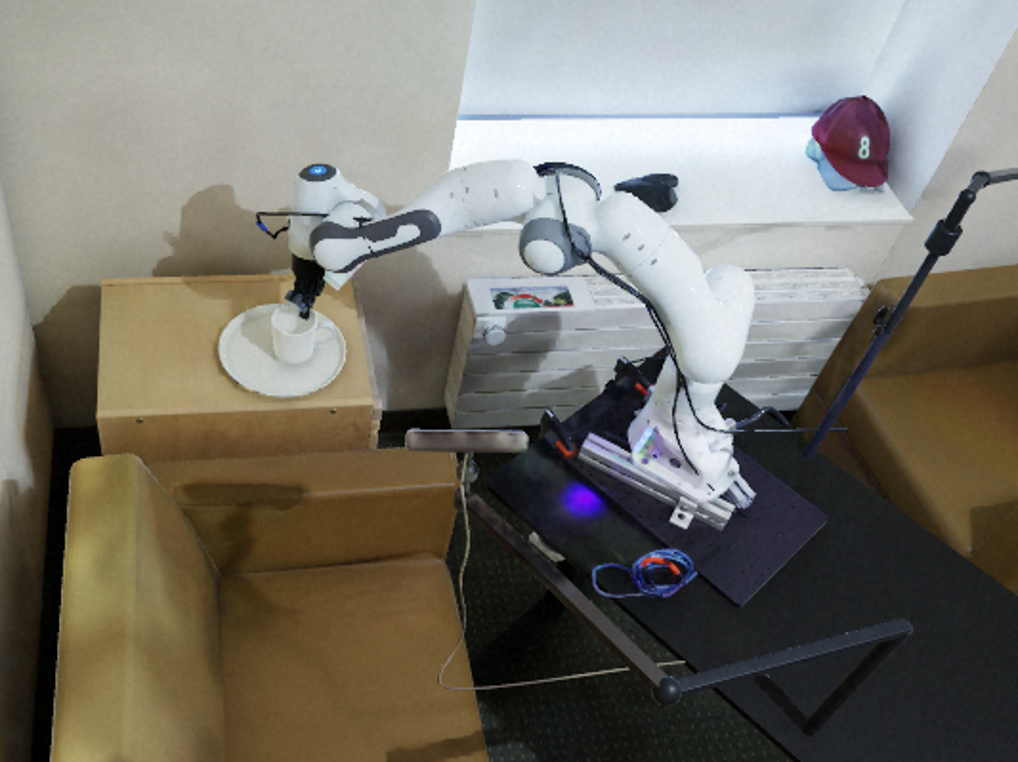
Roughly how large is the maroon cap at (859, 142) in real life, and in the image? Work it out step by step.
Actual size ≈ 24.4 cm
Edges: (834, 103), (885, 183)
Size in the image = √((885 − 834)² + (183 − 103)²) = 95 px
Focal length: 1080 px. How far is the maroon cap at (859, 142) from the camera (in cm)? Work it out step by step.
Depth = focal length × actual size ÷ size in the image = 1080 × 24.4 ÷ 95 = 277.4 cm
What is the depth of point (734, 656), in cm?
188.6
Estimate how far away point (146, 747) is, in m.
1.599
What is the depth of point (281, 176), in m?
2.341
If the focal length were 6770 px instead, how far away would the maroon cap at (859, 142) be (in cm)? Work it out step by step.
Depth = focal length × actual size ÷ size in the image = 6770 × 24.4 ÷ 95 = 1738.8 cm
